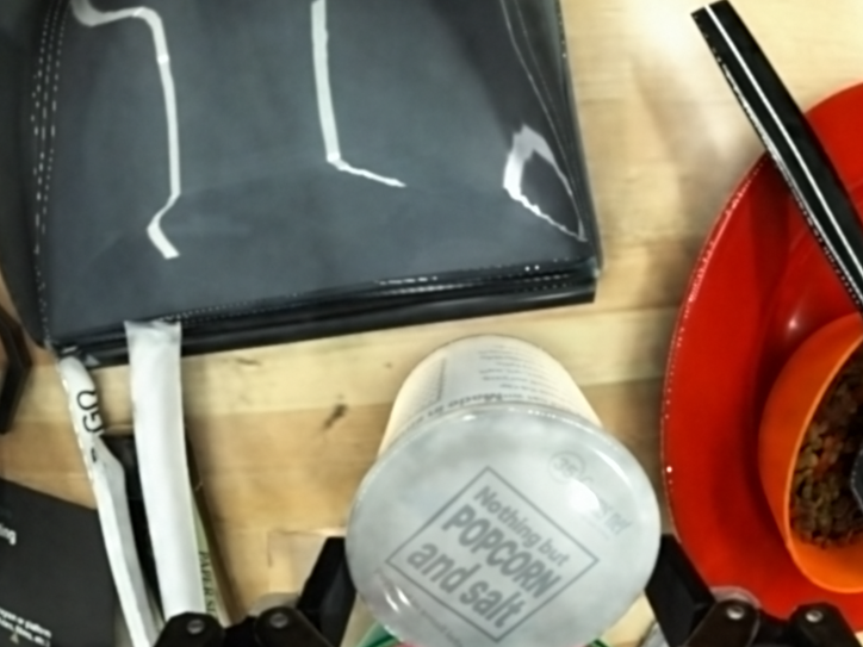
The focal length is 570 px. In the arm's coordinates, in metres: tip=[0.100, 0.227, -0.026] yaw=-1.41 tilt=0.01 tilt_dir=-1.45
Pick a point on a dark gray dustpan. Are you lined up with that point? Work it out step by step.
Dark gray dustpan: at (148, 124)
Where the gripper would land: (493, 474)
Gap right in the picture ≈ -0.133 m
Gap up in the picture ≈ 0.137 m
Picture right, in the arm's axes = (cos(yaw), sin(yaw)) = (cos(-1.41), sin(-1.41)) = (0.160, -0.987)
Picture up, in the arm's axes = (-sin(yaw), cos(yaw)) = (0.987, 0.160)
Move = gap right * picture right + gap up * picture up = -0.133 * (0.160, -0.987) + 0.137 * (0.987, 0.160) = (0.114, 0.153) m
New position = tip + move = (0.100, 0.227) + (0.114, 0.153) = (0.214, 0.380) m
Distance to move = sqrt(0.114^2 + 0.153^2) = 0.191 m
Lined up (within 0.02 m)? 0.191 >= 0.02, so no
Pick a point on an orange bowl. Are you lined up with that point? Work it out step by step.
Orange bowl: at (789, 391)
Where the gripper would land: (493, 474)
Gap right in the picture ≈ 0.104 m
Gap up in the picture ≈ 0.040 m
Picture right, in the arm's axes = (cos(yaw), sin(yaw)) = (cos(-1.41), sin(-1.41)) = (0.160, -0.987)
Picture up, in the arm's axes = (-sin(yaw), cos(yaw)) = (0.987, 0.160)
Move = gap right * picture right + gap up * picture up = 0.104 * (0.160, -0.987) + 0.040 * (0.987, 0.160) = (0.056, -0.096) m
New position = tip + move = (0.100, 0.227) + (0.056, -0.096) = (0.156, 0.131) m
Distance to move = sqrt(0.056^2 + (-0.096)^2) = 0.111 m
Lined up (within 0.02 m)? 0.111 >= 0.02, so no
